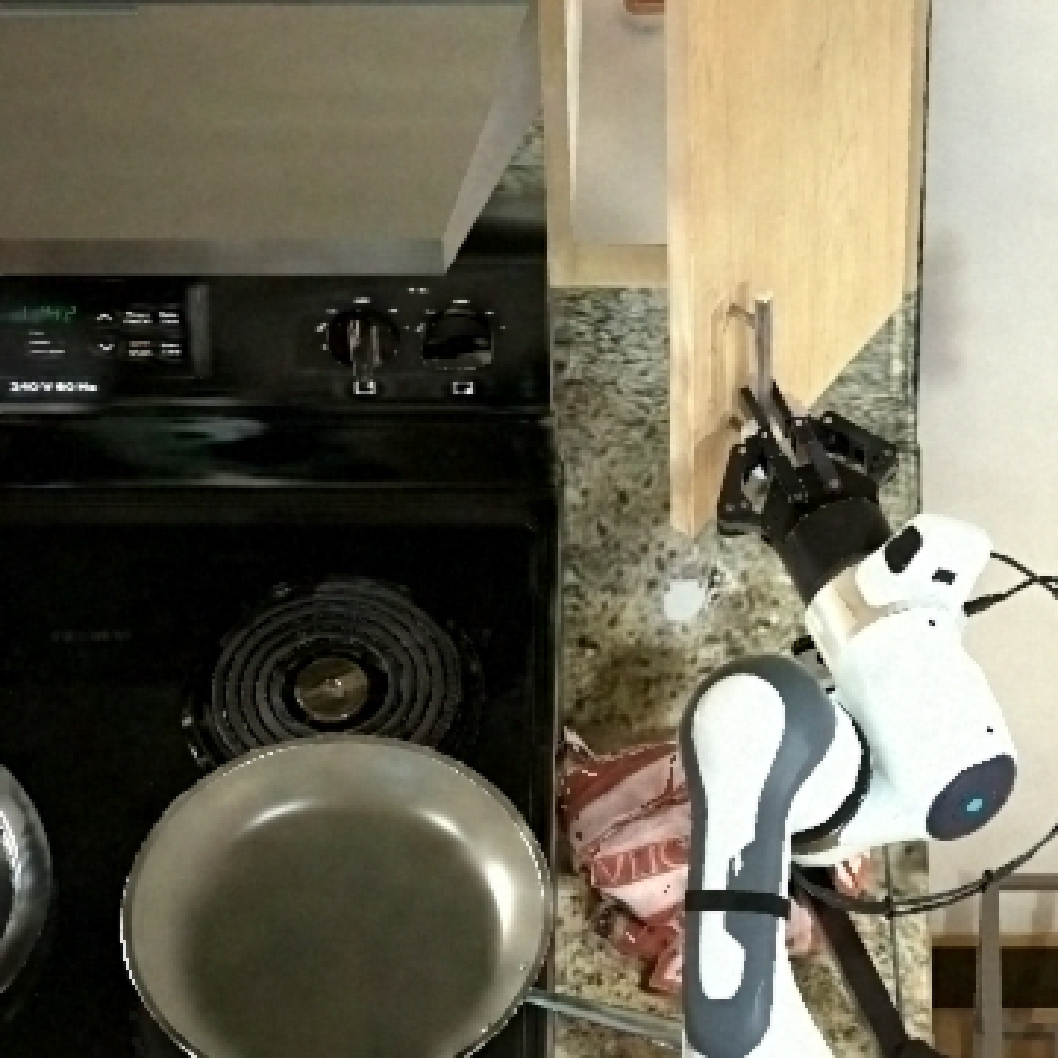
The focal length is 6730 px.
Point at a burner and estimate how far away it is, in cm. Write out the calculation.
Position in the image: (339, 686)
Edge pixels: (214, 670), (454, 663)
Size in pixels = sqrt((454 - 214)^2 + (670 - 663)^2) = 240 px
Physical size ≈ 18.2 cm
Distance = focal length * physical size / size in pixels = 6730 * 18.2 / 240 = 510.4 cm
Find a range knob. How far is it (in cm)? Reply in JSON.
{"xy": [368, 333], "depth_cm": 503.5}
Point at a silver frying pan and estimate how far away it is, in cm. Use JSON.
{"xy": [433, 924], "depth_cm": 499.1}
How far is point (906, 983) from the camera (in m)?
5.06
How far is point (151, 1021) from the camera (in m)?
4.96
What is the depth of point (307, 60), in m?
4.41
